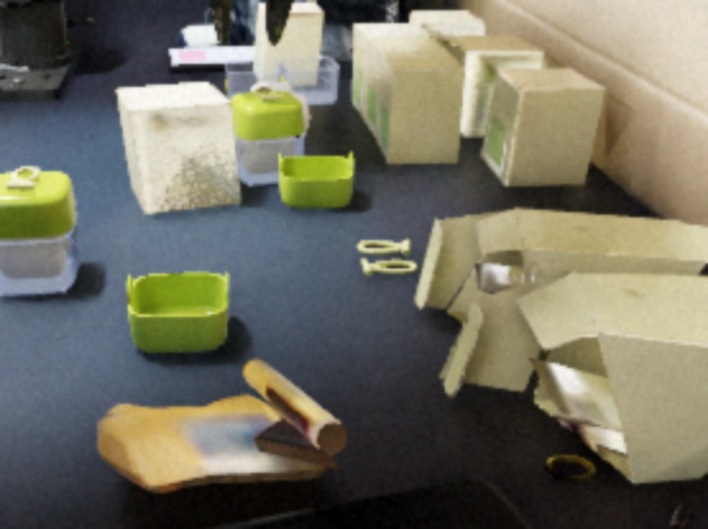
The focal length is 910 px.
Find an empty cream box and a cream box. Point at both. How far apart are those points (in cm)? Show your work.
Empty cream box: at (676, 356), depth: about 32.0 cm
Cream box: at (387, 31), depth: about 73.0 cm
Gap in the image plane: about 20.0 cm
Depth gap = 73.0 - 32.0 = 41.0 cm
Straight-line distance = sqrt(gap in the image plane^2 + depth gap^2) = sqrt(20.0^2 + 41.0^2) = 45.6 cm
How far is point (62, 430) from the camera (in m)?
0.362
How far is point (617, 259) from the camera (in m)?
0.388
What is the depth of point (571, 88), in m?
0.575
